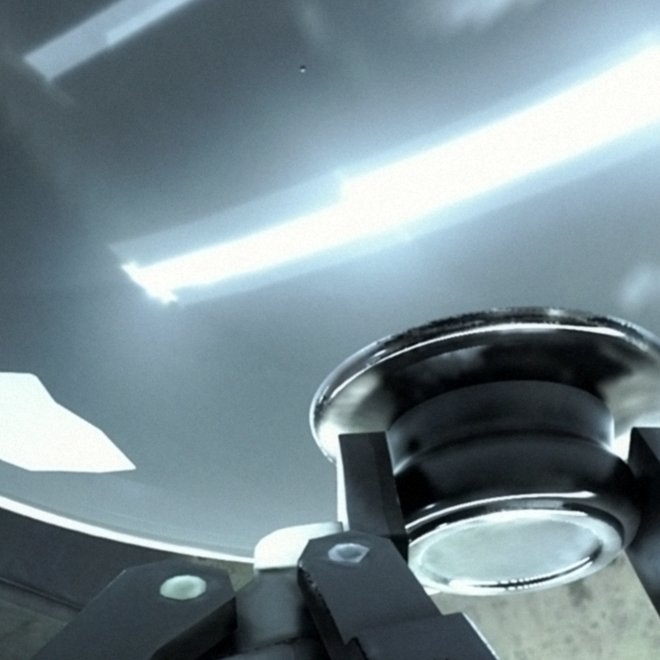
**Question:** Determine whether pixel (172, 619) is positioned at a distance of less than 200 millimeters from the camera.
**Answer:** yes

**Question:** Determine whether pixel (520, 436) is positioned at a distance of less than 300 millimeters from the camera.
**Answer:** yes

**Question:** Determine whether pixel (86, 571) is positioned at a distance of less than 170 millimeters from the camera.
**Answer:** no

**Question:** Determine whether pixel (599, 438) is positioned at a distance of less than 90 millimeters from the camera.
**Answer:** no

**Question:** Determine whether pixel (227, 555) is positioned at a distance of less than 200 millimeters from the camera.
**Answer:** no

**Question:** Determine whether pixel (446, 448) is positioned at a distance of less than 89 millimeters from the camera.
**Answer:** no

